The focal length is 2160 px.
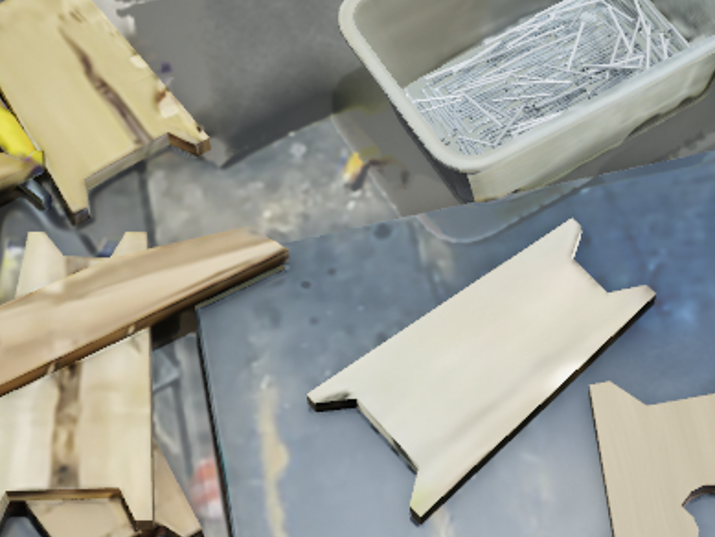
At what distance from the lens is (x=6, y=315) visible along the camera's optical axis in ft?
3.358

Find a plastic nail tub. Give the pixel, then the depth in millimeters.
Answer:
(423, 6), 1087 millimeters

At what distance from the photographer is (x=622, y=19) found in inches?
44.54

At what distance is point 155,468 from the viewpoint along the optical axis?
1.004m

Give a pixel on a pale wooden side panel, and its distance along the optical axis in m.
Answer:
[554, 317], 1.017 m

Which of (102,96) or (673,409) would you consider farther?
(102,96)

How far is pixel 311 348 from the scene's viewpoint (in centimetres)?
102.5

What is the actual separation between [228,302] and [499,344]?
0.437 feet

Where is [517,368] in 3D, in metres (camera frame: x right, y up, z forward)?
(0.074, -0.047, 1.004)

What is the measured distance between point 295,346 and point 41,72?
21.6 centimetres

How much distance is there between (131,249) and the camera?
3.451ft

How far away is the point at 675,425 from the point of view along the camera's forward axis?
985mm

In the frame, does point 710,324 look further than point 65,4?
No

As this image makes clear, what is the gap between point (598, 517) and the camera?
975mm

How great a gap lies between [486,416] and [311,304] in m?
0.106

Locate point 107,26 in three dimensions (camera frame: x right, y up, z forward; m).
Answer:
(-0.132, 0.127, 1.135)

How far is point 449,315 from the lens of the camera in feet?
3.346

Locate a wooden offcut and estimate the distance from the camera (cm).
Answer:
(100, 523), 99.1 cm

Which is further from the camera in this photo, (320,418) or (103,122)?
(103,122)

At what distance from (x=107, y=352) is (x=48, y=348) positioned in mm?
29
